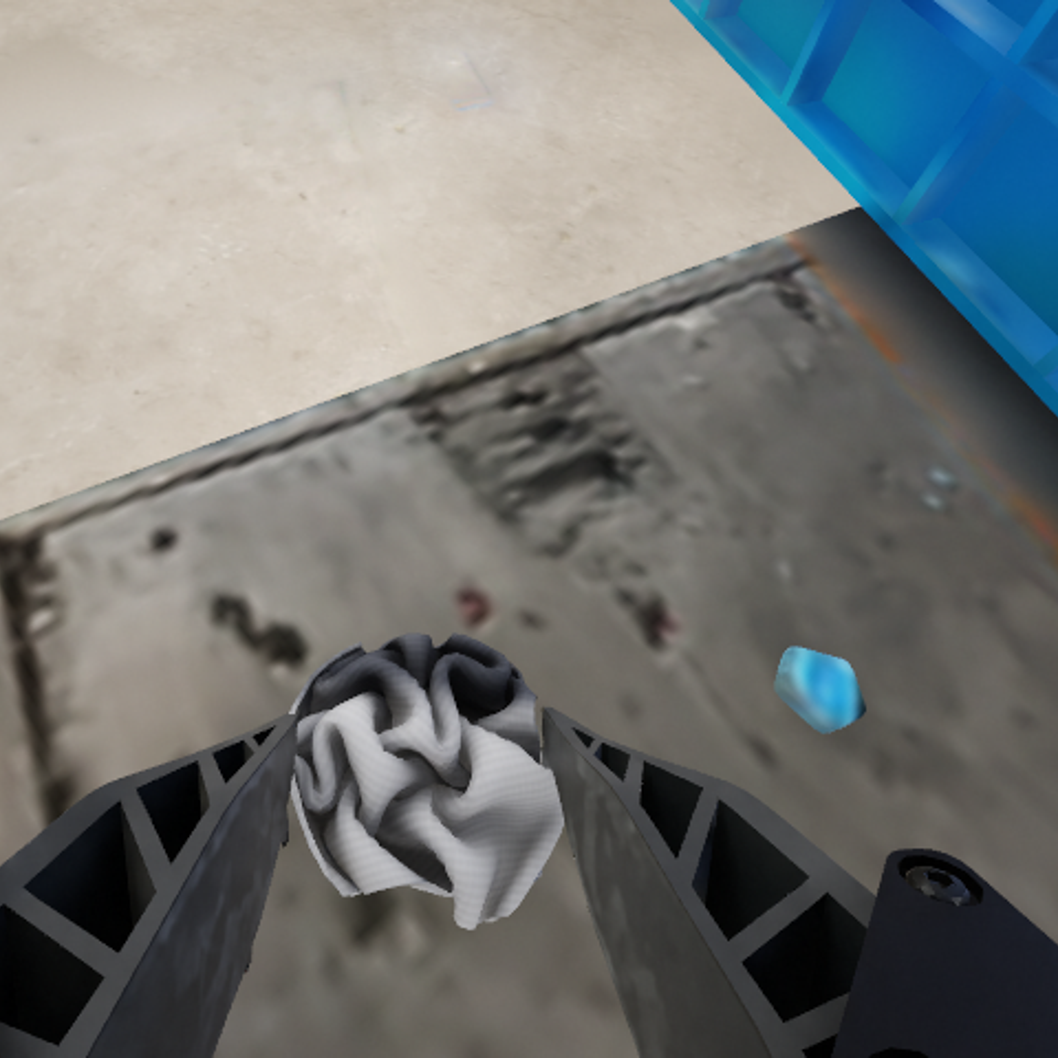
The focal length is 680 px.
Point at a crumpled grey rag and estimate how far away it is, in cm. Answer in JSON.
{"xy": [400, 805], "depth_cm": 11.0}
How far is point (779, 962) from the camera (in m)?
0.06
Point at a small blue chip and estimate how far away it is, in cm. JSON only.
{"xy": [816, 697], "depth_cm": 13.9}
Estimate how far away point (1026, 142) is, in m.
0.16
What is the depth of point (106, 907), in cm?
7.5
